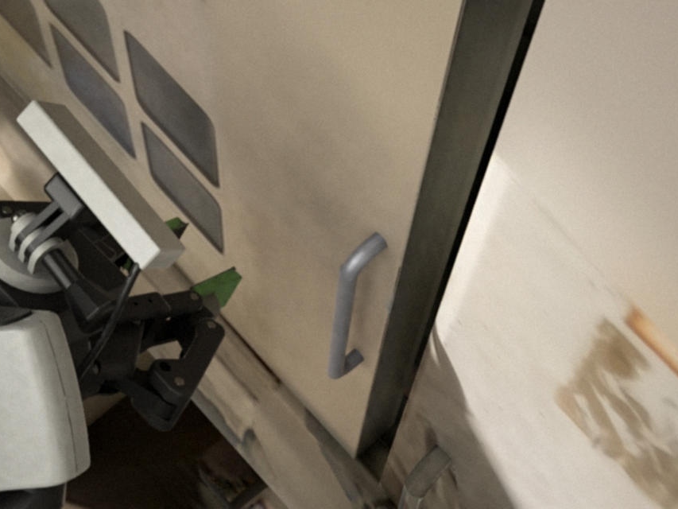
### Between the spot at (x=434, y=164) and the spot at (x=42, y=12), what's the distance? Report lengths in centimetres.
roughly 44.5 cm

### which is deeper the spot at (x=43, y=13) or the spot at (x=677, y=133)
The spot at (x=43, y=13) is further.

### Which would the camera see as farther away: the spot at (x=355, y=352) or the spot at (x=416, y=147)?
The spot at (x=355, y=352), by depth.

